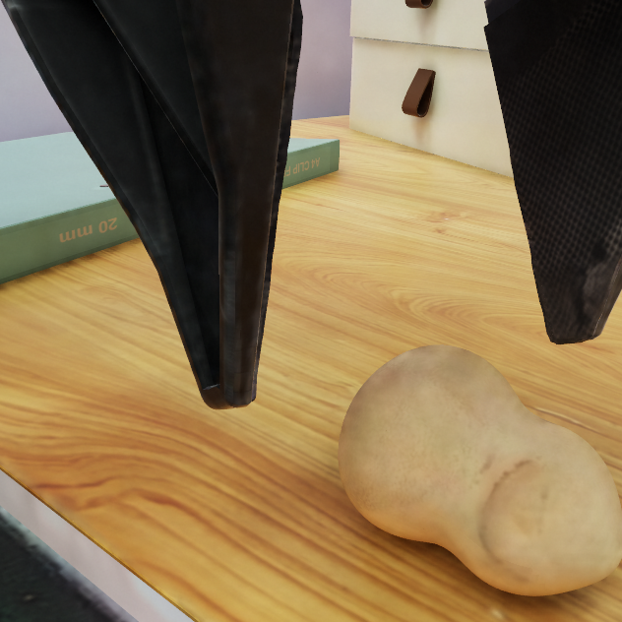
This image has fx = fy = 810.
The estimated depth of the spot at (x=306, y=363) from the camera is 9.6 inches.
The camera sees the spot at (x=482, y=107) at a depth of 21.7 inches.
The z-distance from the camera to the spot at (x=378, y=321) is 11.0 inches.
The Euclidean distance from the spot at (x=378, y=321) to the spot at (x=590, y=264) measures 4.9 inches.
